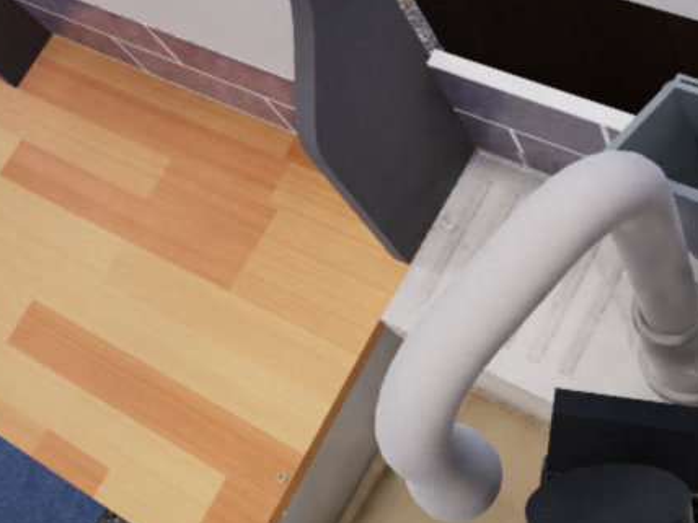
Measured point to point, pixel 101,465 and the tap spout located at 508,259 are 0.390 m apart.
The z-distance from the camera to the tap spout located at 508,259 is 0.346 m.
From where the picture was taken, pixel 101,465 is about 0.667 m away.
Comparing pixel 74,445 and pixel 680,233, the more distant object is pixel 74,445.
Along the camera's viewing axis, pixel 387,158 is 0.571 m out.
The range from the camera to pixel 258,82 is 0.633 m.
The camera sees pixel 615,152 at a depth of 0.368 m.
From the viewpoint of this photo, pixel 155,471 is 0.652 m away.
